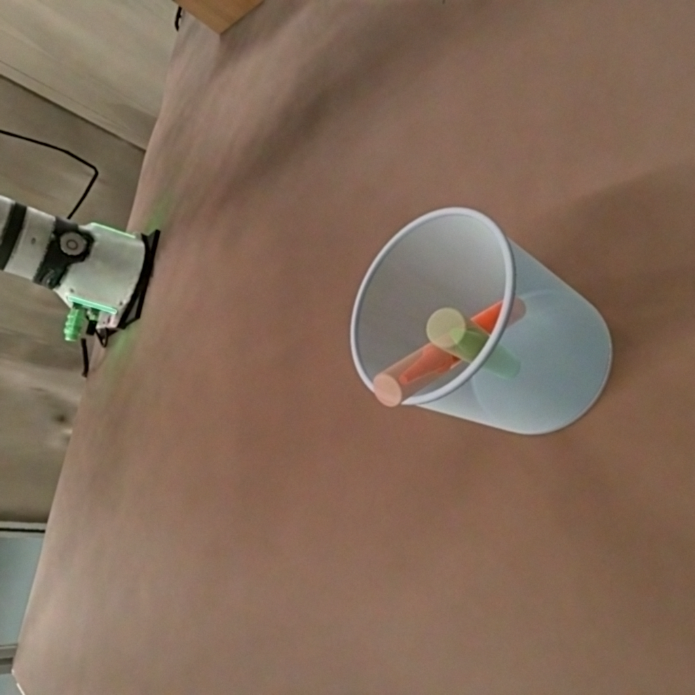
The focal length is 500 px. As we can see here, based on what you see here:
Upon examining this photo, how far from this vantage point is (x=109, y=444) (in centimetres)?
78.8

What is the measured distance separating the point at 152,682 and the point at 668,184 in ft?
1.94

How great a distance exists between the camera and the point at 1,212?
0.75m

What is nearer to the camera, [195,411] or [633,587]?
[633,587]

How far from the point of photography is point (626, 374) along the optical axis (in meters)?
0.24

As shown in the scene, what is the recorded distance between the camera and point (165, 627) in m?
0.50

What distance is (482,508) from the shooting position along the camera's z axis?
279 millimetres

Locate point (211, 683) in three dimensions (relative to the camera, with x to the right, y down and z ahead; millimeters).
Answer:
(-114, 281, 420)

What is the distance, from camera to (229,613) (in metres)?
0.43

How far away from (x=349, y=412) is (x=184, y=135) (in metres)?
0.81

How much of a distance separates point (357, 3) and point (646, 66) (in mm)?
405

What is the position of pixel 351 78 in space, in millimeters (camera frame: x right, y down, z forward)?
(5, -284, 530)

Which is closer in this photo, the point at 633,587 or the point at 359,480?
the point at 633,587

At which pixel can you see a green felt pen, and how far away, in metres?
(465,346), 0.179 metres

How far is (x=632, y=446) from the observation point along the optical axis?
231 millimetres

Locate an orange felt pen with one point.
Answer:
(402, 380)

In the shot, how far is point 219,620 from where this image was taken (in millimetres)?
436

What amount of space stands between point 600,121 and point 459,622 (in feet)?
0.96

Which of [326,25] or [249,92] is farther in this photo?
[249,92]
